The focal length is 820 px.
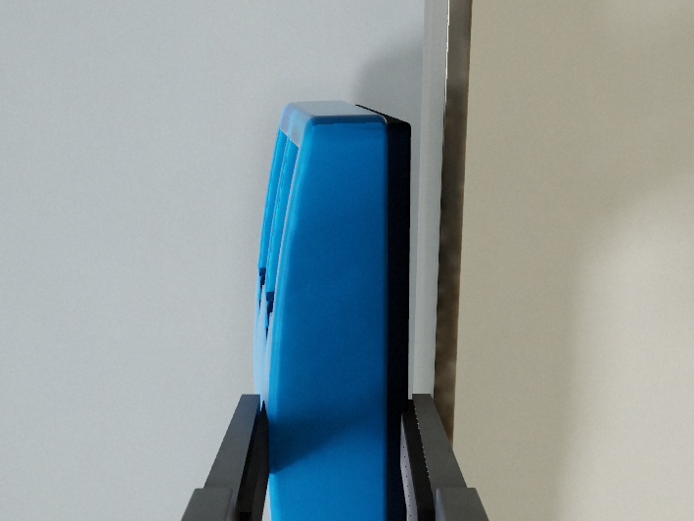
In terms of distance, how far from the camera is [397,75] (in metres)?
0.227

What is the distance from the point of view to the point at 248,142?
0.230 metres

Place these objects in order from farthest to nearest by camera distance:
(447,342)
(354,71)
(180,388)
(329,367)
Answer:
(180,388) > (354,71) > (447,342) > (329,367)

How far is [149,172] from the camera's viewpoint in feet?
0.755

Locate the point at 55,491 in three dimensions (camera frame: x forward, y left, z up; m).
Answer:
(0.255, 0.091, -0.072)

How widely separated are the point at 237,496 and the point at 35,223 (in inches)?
4.94

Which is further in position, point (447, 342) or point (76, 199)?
point (76, 199)

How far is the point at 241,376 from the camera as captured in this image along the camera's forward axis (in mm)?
248

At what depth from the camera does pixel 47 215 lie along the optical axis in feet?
0.759

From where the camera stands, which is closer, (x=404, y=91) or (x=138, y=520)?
(x=404, y=91)

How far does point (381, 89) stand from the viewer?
0.749ft

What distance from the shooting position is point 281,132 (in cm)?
19.8

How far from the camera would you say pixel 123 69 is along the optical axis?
0.728ft

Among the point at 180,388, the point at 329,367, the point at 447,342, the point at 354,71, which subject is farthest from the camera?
the point at 180,388

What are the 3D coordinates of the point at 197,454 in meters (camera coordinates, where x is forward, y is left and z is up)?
(0.255, 0.047, -0.061)

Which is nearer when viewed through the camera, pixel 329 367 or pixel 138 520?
pixel 329 367

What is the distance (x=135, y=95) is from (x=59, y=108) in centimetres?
2.1

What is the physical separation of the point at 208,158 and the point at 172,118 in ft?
0.047

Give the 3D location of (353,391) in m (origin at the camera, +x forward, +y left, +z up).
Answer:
(0.170, -0.001, -0.027)

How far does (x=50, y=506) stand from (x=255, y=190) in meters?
0.120

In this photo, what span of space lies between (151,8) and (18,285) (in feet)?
0.290

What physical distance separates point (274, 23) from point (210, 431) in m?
0.124

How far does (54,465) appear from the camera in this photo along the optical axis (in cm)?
25.2
